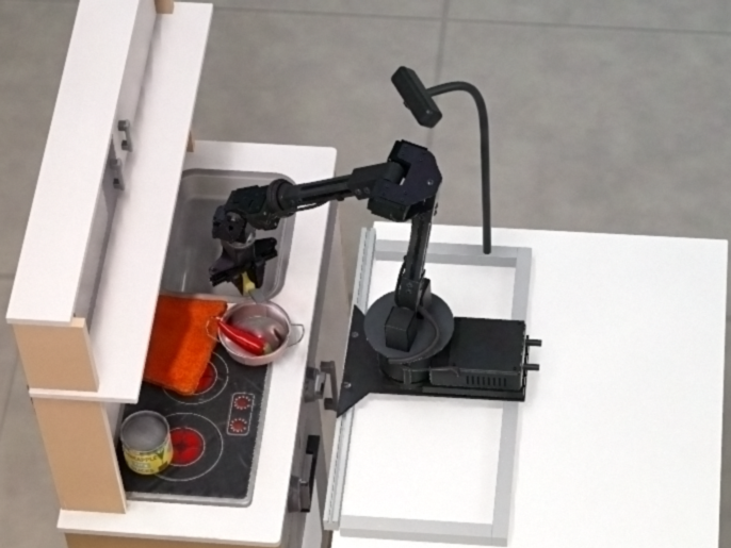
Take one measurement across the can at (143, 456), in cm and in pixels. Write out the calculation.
Actual size ≈ 6.1 cm
Opposite edges: (125, 460), (172, 452)
Size in pixels = √((172 - 125)² + (460 - 452)²) = 48 px
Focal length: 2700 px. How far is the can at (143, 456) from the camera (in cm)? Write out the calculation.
Depth = focal length · actual size / size in pixels = 2700 · 6.1 / 48 = 343.1 cm
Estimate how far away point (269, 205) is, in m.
3.388
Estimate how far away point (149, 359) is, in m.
3.601
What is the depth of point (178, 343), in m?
3.616
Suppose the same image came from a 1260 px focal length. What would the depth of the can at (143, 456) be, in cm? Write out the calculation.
Depth = focal length · actual size / size in pixels = 1260 · 6.1 / 48 = 160.1 cm
